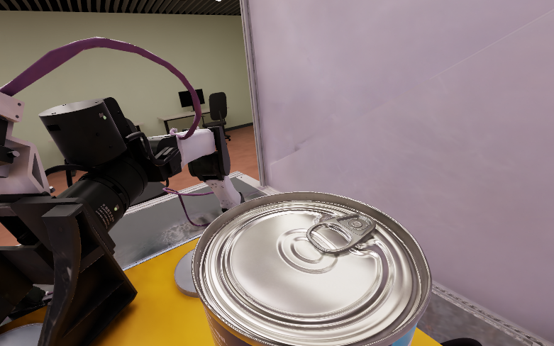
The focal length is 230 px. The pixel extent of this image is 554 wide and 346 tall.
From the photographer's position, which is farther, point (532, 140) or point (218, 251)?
point (532, 140)

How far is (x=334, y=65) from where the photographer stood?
2.370 feet

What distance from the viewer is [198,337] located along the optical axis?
0.525 ft

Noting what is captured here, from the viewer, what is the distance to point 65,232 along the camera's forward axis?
5.15 inches

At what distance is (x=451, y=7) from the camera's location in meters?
0.502

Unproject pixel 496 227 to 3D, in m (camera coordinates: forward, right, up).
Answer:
(0.544, 0.457, -0.121)

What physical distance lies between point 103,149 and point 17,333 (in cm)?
16.9

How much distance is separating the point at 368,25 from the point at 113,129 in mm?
638

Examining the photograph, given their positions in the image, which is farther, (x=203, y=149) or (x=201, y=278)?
(x=203, y=149)

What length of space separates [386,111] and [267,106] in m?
0.516

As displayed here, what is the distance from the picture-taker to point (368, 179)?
2.450 feet

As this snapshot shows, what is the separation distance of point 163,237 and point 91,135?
738mm

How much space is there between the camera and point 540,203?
487 mm

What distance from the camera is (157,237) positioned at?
2.719 ft

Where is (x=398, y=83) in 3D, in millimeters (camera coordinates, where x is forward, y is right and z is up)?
(609, 281, 212)

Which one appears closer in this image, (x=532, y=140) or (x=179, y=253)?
(x=179, y=253)

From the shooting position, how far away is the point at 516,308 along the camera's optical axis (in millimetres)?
554
